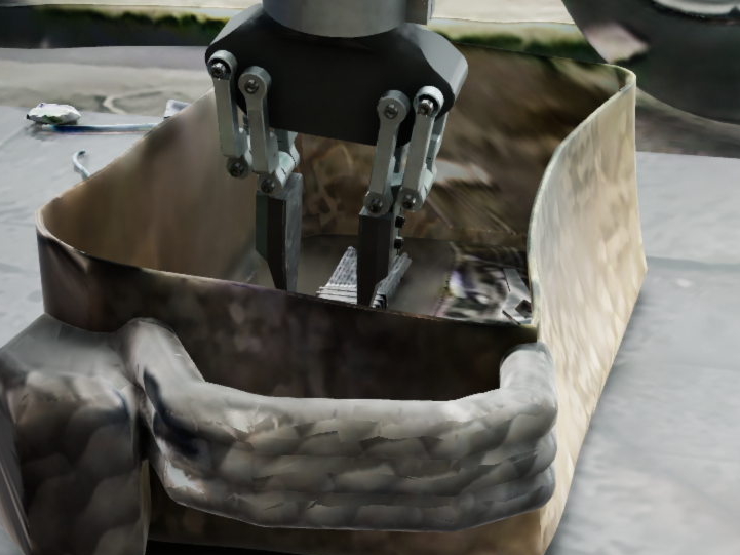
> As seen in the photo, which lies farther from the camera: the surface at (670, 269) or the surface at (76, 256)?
surface at (670, 269)
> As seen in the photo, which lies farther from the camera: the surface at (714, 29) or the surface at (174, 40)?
surface at (174, 40)
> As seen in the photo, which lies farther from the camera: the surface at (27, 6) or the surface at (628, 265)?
surface at (27, 6)
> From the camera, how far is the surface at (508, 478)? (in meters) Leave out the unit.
0.47
